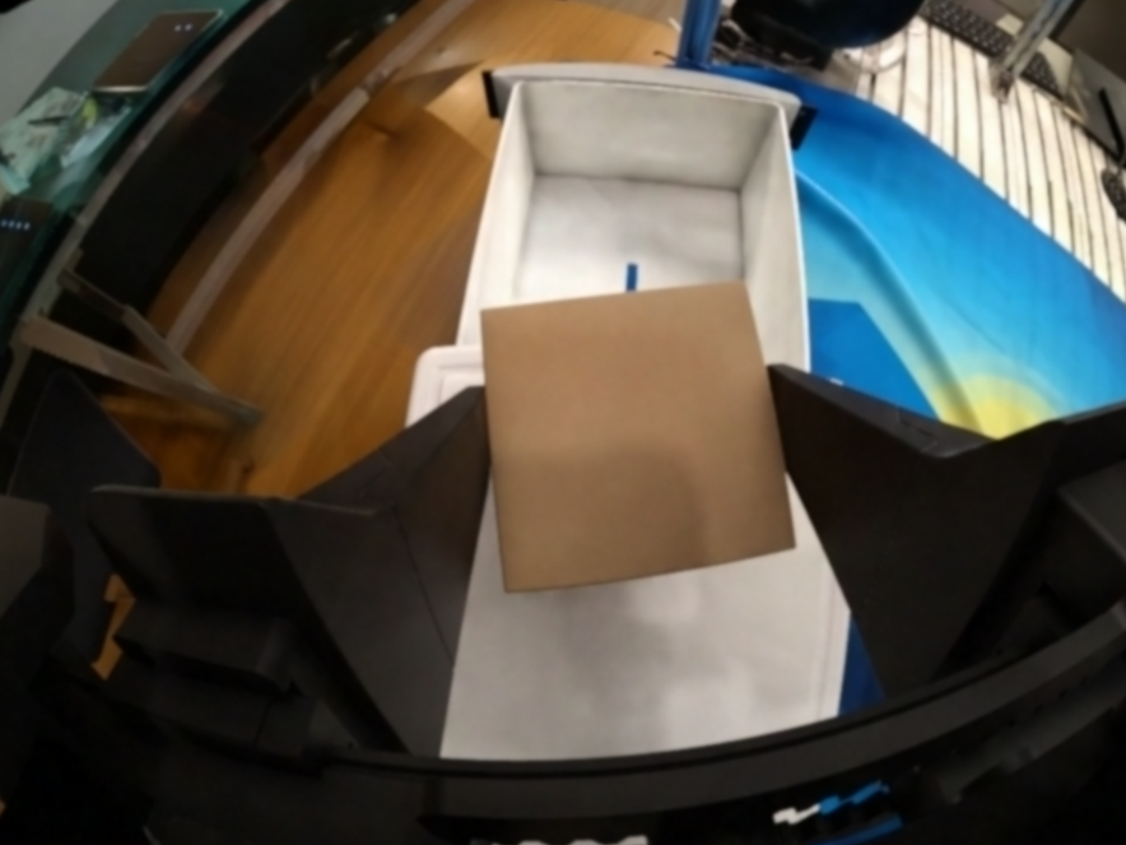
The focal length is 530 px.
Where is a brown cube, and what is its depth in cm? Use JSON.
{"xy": [614, 395], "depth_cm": 10.5}
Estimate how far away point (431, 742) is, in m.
0.06
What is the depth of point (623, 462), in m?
0.10
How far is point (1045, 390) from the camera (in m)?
0.38
